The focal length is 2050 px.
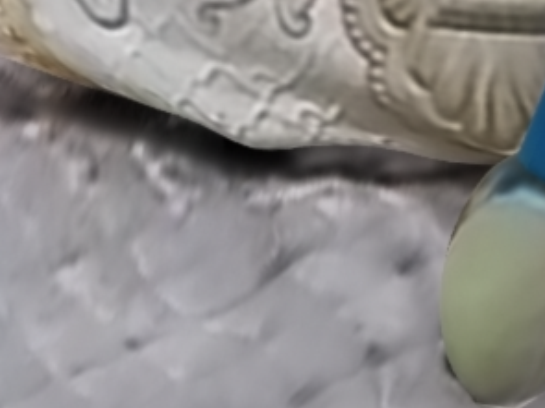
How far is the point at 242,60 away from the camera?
2.930ft

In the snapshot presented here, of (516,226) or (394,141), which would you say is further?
(394,141)

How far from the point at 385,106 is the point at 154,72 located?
0.104 metres

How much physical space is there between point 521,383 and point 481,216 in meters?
0.068

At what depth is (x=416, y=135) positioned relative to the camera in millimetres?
893

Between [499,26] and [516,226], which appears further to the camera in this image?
[499,26]

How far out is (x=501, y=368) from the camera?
0.806 m

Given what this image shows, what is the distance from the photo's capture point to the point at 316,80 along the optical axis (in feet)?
2.921

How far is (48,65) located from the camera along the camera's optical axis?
3.076ft

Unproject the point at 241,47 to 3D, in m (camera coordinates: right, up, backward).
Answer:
(-0.014, 0.068, -0.891)

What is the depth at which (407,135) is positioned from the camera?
894mm

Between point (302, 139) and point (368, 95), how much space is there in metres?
0.040

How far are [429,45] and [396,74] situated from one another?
0.066ft

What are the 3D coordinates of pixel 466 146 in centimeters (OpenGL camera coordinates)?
(8.4, 2.5, -89.2)

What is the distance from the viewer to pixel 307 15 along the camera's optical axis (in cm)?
87.9

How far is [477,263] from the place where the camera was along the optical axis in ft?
2.663

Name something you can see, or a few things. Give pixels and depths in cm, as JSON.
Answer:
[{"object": "green blue toy", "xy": [527, 261], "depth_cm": 80.5}]
